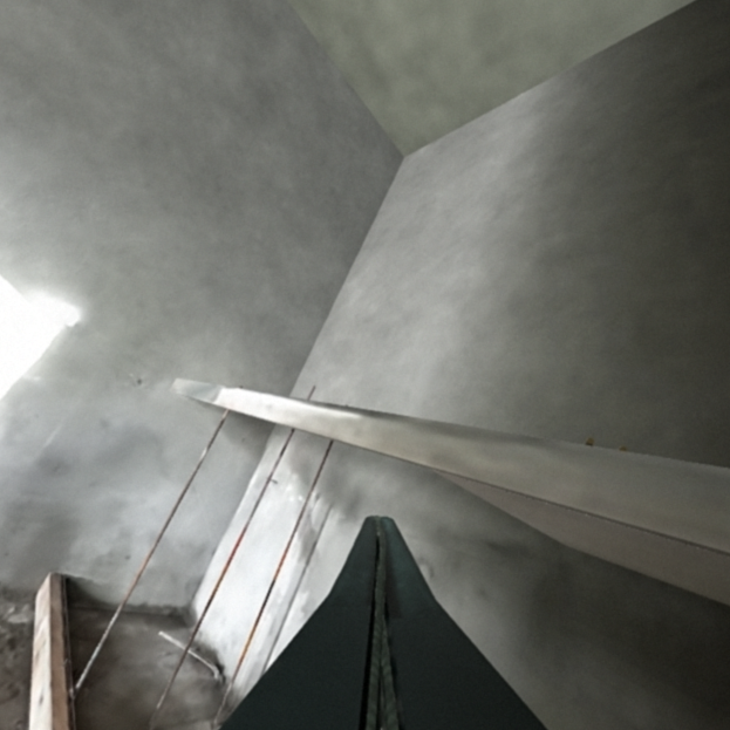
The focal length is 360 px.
1. how far is it the long straight board at x=639, y=527 to the spot at x=59, y=625
(in millimeters)
roughly 1513 millimeters
2. What's the camera depth reading for the long straight board at x=639, y=527? (in millimeters)
roughly 311 millimeters
3. In the actual world, the spot at x=663, y=537 is how far from the spot at x=368, y=540? (in millimeters)
roughly 357 millimeters
4. Does the spot at x=663, y=537 lie farther from the camera than the spot at x=464, y=462? (Y/N)
N
5. I want the depth gap: how far behind the spot at x=368, y=540 is the spot at x=563, y=463? (in millimeters)
roughly 295 millimeters
